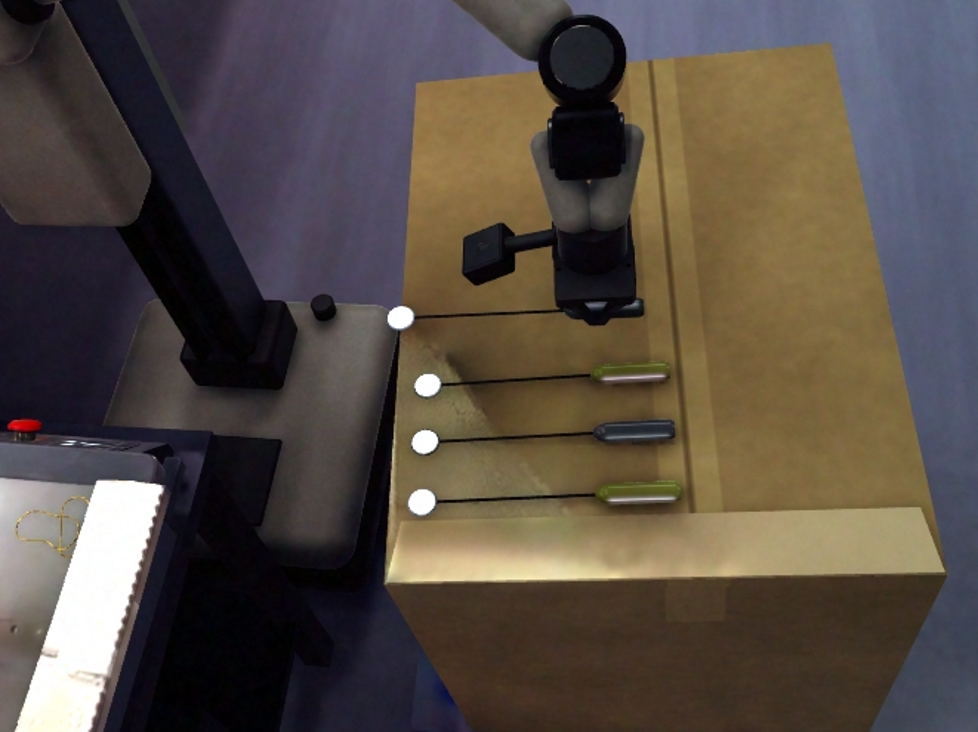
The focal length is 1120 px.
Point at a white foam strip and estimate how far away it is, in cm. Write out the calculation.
Position in the image: (92, 658)
Edges: (51, 622), (127, 646)
Size in the image = √((127 − 51)² + (646 − 622)²) = 80 px
True size ≈ 7.6 cm
Distance = focal length × true size / size in the image = 1120 × 7.6 / 80 = 106.4 cm
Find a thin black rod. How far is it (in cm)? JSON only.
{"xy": [406, 317], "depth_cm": 103.9}
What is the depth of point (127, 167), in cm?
129.1
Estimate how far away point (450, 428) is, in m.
1.025
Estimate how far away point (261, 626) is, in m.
1.613
